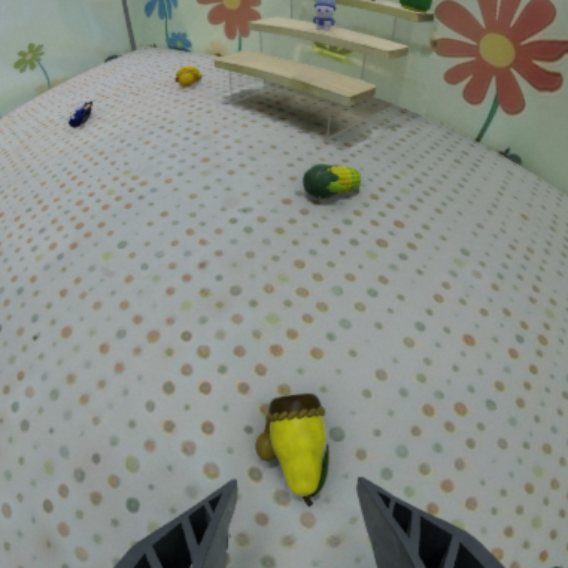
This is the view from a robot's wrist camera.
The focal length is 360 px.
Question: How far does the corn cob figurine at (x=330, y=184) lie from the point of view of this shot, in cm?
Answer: 27.4 centimetres, roughly.

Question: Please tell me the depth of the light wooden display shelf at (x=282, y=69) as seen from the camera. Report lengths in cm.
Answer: Roughly 34.8 centimetres.

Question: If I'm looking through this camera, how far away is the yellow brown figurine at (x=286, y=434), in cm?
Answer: Approximately 15.1 centimetres.

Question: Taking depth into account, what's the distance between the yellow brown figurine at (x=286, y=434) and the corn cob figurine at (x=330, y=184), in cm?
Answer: Roughly 19.6 centimetres.

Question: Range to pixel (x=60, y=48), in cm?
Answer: About 53.7 centimetres.

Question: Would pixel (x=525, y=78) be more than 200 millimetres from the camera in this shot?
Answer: yes

